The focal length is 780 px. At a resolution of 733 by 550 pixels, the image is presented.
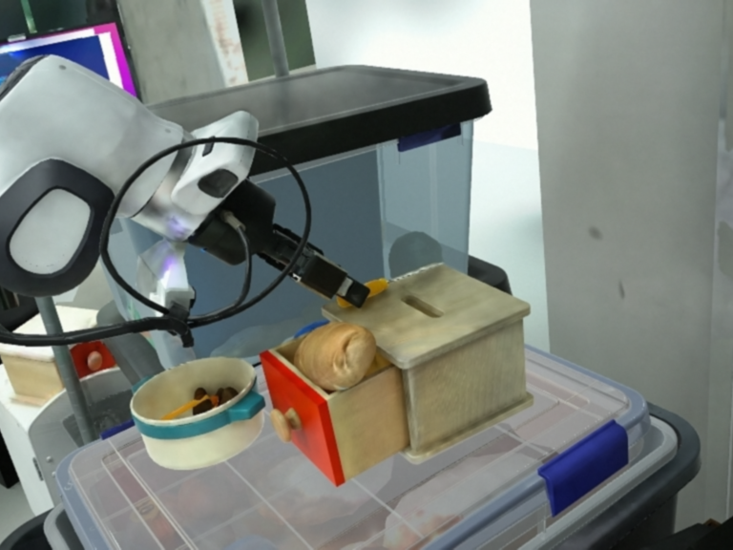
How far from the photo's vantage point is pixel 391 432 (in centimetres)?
70.2

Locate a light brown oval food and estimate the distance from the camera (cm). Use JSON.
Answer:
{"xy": [344, 355], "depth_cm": 62.6}

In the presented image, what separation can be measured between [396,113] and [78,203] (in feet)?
1.605

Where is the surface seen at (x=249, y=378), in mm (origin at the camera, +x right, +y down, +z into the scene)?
(-120, 106, 801)

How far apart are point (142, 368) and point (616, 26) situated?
1.058 meters

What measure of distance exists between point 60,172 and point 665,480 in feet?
1.990

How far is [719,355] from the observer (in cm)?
155.2

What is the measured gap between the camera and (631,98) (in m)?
1.508

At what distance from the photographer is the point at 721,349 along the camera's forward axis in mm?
1544

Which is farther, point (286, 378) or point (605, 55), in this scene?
point (605, 55)

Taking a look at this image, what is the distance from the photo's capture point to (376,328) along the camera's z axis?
2.360ft

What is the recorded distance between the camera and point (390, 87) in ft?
3.669

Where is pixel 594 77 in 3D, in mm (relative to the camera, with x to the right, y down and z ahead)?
(449, -389, 1559)

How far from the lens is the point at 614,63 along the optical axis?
151.0cm

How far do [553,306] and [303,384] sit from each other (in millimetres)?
1310

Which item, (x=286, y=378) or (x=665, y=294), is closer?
(x=286, y=378)

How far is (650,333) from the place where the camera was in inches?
65.93
